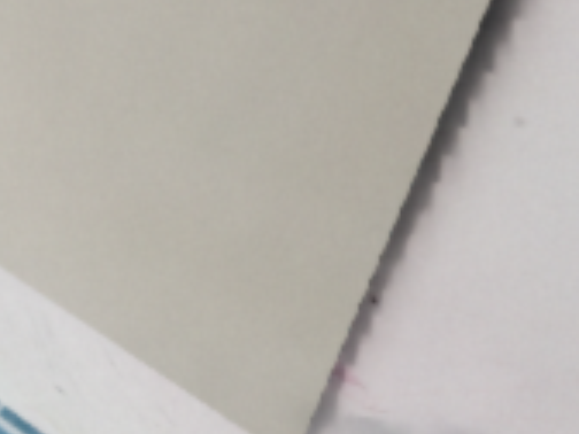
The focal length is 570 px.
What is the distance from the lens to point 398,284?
0.313ft

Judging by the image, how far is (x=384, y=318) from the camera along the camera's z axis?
10.3 cm

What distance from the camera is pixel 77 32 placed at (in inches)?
3.46

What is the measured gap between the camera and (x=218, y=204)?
0.098 meters

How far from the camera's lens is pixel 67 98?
0.100 metres

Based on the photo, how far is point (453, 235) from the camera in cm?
8.4

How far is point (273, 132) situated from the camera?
0.081m
